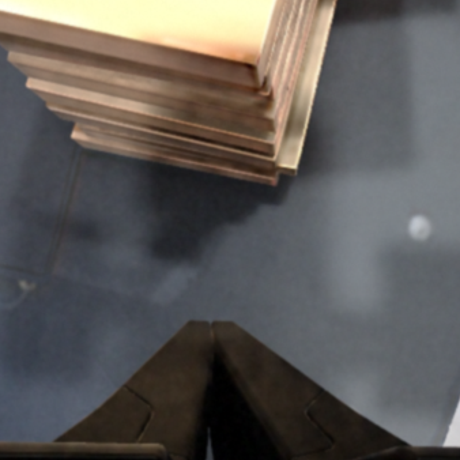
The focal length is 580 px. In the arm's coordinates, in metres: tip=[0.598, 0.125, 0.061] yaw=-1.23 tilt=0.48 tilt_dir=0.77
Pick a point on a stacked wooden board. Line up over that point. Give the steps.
Stacked wooden board: at (45, 91)
Where the gripper would land: (256, 326)
Error right in the picture ≈ -0.071 m
Error up in the picture ≈ 0.080 m
Picture right, in the arm's axes = (cos(yaw), sin(yaw)) = (cos(-1.23), sin(-1.23)) = (0.334, -0.942)
Picture up, in the arm's axes = (-sin(yaw), cos(yaw)) = (0.942, 0.334)
Move = error right × picture right + error up × picture up = -0.071 × (0.334, -0.942) + 0.080 × (0.942, 0.334) = (0.052, 0.094) m
Target = tip + move = (0.598, 0.125) + (0.052, 0.094) = (0.650, 0.219) m
Distance to move = √(0.052² + 0.094²) = 0.107 m
Lined up to begin with (within 0.02 m)? 0.107 ≥ 0.02, so no
